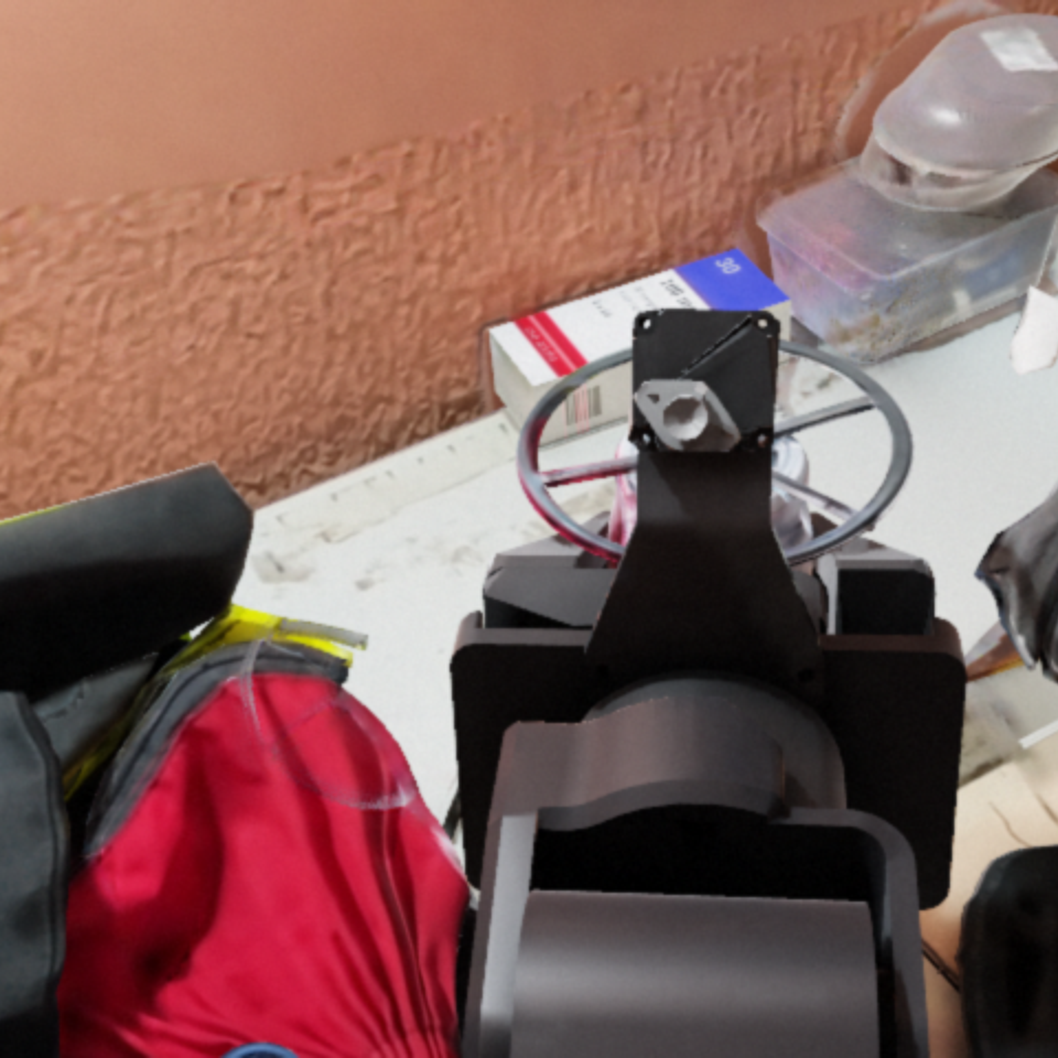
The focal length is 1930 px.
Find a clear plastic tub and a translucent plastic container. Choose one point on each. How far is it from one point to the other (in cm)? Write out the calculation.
Clear plastic tub: at (878, 311), depth ≈ 75.4 cm
Translucent plastic container: at (1030, 73), depth ≈ 70.5 cm
Difference in the image plane ≈ 9.3 cm
Depth difference = 75.4 - 70.5 = 4.9 cm
Total distance = √(difference in the image plane² + depth difference²) = √(9.3² + 4.9²) = 10.5 cm
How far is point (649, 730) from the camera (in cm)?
35.5
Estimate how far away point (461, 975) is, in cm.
52.3
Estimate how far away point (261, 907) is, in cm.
51.1
